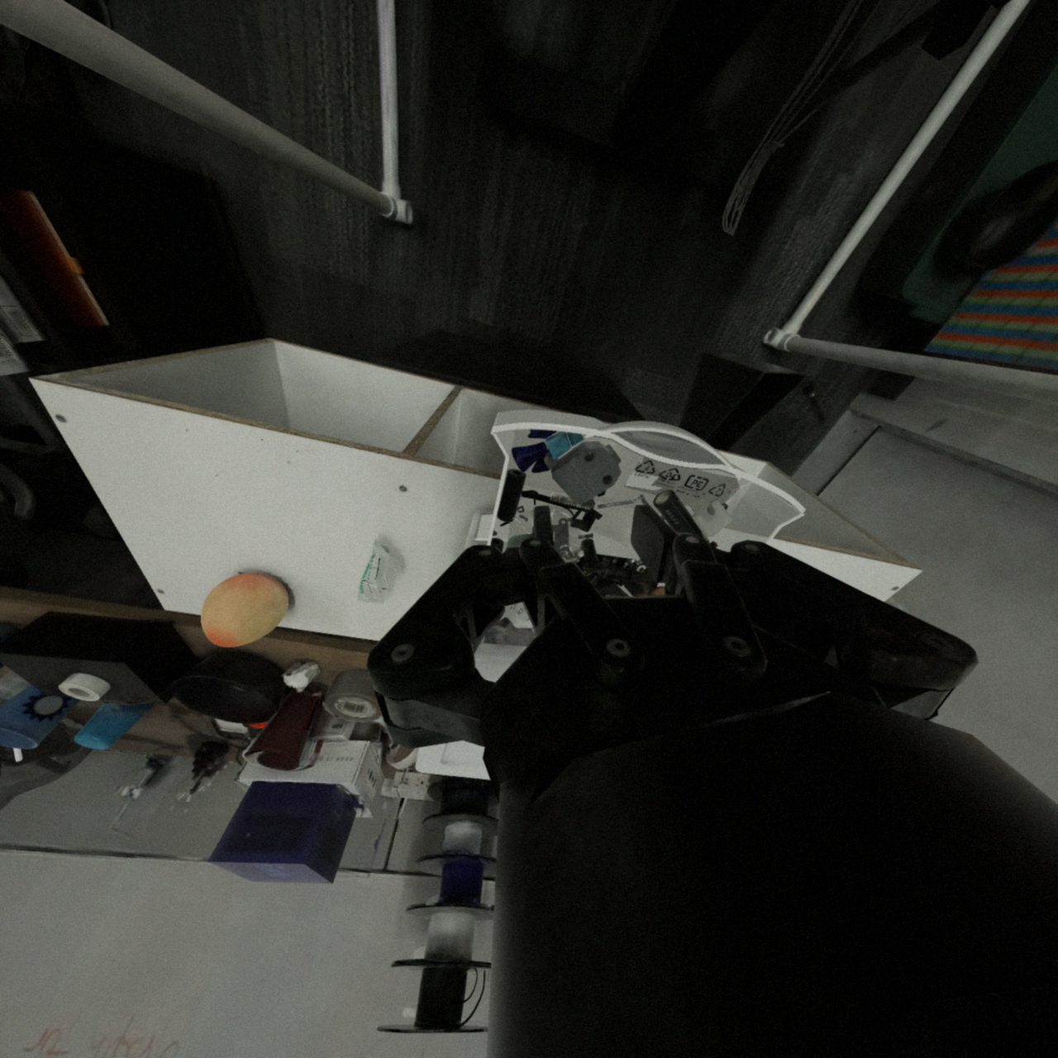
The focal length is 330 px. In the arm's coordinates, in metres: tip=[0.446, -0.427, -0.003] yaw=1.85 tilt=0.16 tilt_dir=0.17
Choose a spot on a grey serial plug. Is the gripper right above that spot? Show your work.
Grey serial plug: pixel (579, 475)
Spot straight below the gripper: (581, 491)
Offset right in the picture ≈ -0.002 m
Offset up in the picture ≈ 0.009 m
Picture right, in the arm's axes = (cos(yaw), sin(yaw)) = (cos(1.85), sin(1.85)) = (-0.276, 0.961)
Picture up, in the arm's axes = (-sin(yaw), cos(yaw)) = (-0.961, -0.276)
Move = offset right · picture right + offset up · picture up = -0.002 · (-0.276, 0.961) + 0.009 · (-0.961, -0.276) = (-0.008, -0.004) m
Target = tip + move = (0.446, -0.427) + (-0.008, -0.004) = (0.438, -0.431) m
Distance to move = √((-0.008)² + (-0.004)²) = 0.009 m
Lined up (within 0.02 m)? 0.009 < 0.02, so yes
